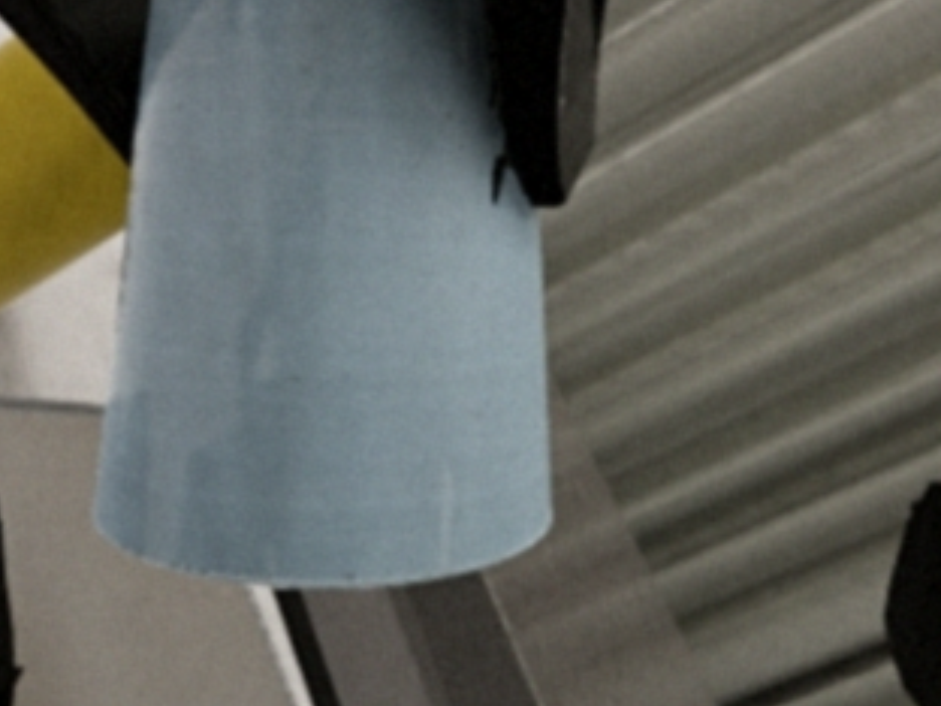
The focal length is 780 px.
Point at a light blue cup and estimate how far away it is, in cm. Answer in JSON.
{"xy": [291, 233], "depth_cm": 9.5}
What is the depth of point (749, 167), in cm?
97.5
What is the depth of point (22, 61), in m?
0.215
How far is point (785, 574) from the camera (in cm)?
84.9
